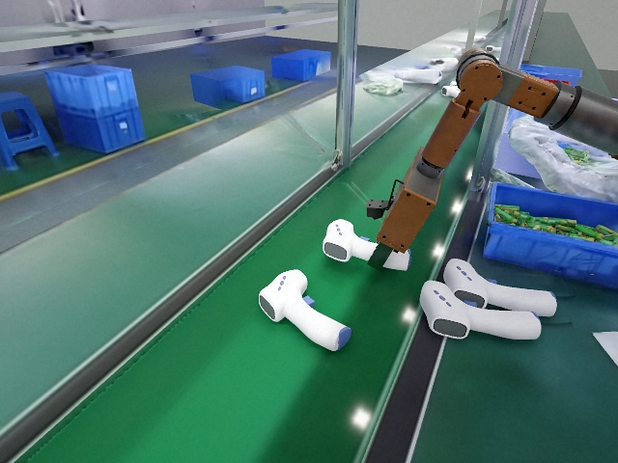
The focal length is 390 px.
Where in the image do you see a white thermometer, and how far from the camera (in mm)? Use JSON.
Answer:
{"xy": [338, 239], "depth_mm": 634}

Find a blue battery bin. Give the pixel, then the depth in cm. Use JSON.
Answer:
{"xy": [525, 248], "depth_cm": 64.1}

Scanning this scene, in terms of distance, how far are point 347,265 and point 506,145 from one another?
1.869 ft

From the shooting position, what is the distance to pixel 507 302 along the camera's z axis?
21.92 inches

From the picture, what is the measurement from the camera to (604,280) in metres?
0.614

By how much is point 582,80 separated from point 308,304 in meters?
2.108

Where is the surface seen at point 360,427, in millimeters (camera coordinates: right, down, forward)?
(58, 220, 436)

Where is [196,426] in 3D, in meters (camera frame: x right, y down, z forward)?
(-0.126, 0.218, 0.435)

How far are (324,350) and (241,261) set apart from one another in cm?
24.0

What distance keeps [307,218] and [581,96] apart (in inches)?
19.70

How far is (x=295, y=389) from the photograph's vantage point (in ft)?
1.562

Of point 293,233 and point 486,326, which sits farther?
point 293,233

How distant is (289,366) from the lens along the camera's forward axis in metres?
0.505

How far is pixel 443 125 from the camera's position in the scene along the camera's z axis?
0.486m

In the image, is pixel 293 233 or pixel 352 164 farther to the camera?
pixel 352 164

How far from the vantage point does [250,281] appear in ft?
2.118

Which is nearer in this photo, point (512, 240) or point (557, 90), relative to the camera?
point (557, 90)

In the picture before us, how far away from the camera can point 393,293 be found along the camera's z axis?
62.3 cm

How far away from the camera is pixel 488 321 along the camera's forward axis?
0.516 meters
